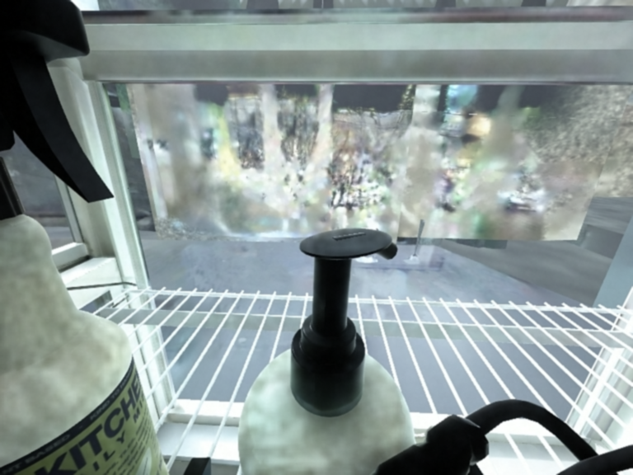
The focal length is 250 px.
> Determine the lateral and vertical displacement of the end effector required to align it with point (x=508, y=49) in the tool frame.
22 cm right; 30 cm up
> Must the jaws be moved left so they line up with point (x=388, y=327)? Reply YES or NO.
NO
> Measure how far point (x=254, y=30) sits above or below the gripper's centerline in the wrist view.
31 cm up
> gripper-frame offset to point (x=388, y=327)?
9 cm right; 5 cm down; 22 cm forward
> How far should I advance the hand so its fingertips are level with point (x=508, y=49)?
20 cm
